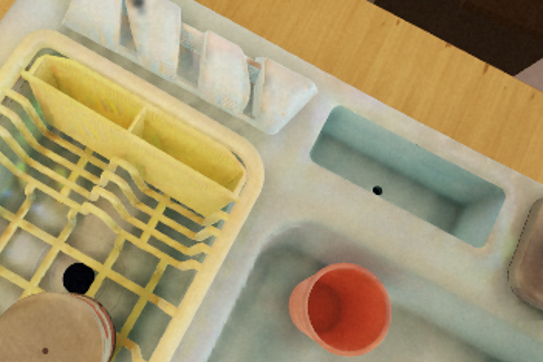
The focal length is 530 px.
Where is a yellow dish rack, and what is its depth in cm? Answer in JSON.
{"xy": [141, 147], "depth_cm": 24.6}
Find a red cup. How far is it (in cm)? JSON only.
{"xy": [348, 291], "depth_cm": 28.3}
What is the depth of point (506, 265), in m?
0.253
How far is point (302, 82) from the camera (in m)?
0.246
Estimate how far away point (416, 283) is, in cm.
25.9
